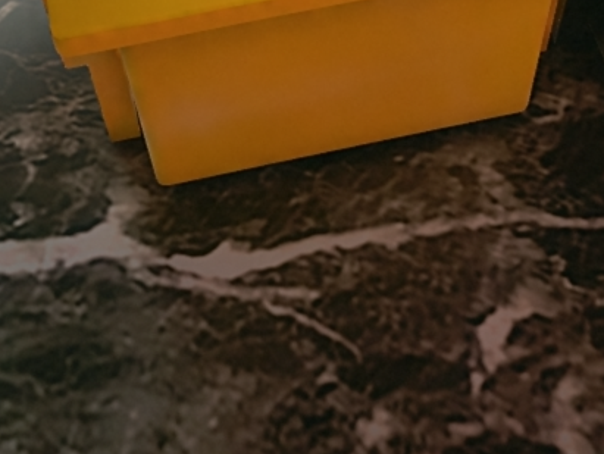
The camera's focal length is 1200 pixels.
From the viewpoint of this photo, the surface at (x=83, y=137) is 0.31 m away.
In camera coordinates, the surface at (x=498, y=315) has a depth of 0.28 m.
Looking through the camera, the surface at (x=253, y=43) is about 0.26 m away.
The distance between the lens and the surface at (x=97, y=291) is 0.29 m.
